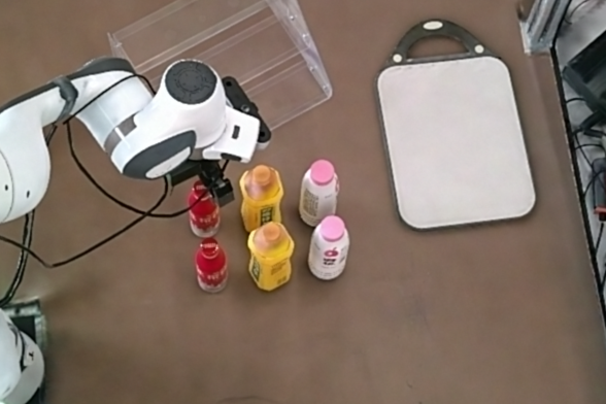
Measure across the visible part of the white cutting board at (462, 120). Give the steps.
Physical size ≈ 24.9 cm
Edges: (382, 135), (519, 111)
Apparent size = √((519 - 382)² + (135 - 111)²) = 139 px
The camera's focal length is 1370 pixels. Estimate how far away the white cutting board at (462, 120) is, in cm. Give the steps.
Depth = focal length × physical size / apparent size = 1370 × 24.9 / 139 = 245.4 cm
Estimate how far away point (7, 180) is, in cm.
162.8
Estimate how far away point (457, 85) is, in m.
2.450
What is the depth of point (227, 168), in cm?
239.2
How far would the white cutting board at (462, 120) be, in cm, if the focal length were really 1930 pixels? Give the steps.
Depth = focal length × physical size / apparent size = 1930 × 24.9 / 139 = 345.7 cm
